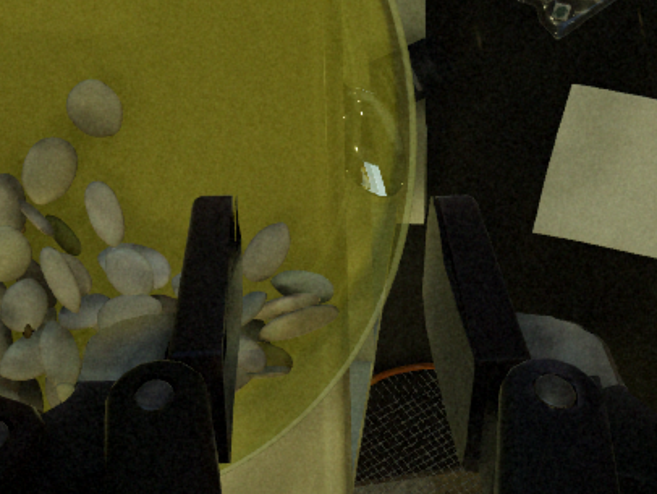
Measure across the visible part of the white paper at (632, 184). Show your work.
Actual span ~ 16.4 cm
Opposite edges: (619, 249), (650, 99)
Apparent span = sqrt((650 - 619)**2 + (249 - 99)**2) = 153 px
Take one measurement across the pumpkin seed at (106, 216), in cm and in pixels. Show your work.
Actual span ~ 1.6 cm
Opposite edges: (94, 181), (116, 246)
Apparent span = sqrt((116 - 94)**2 + (246 - 181)**2) = 69 px
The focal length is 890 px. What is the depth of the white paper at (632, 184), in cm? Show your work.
Distance from the camera = focal length * actual span / apparent span = 890 * 16.4 / 153 = 95.4 cm
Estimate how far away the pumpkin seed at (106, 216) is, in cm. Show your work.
Distance from the camera = focal length * actual span / apparent span = 890 * 1.6 / 69 = 20.6 cm
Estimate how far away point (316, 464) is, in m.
0.22
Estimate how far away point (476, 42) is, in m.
0.91
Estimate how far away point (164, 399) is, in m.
0.10
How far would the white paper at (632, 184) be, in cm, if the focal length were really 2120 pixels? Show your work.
Distance from the camera = focal length * actual span / apparent span = 2120 * 16.4 / 153 = 227.2 cm
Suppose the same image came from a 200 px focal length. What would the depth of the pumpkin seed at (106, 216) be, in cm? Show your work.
Distance from the camera = focal length * actual span / apparent span = 200 * 1.6 / 69 = 4.6 cm
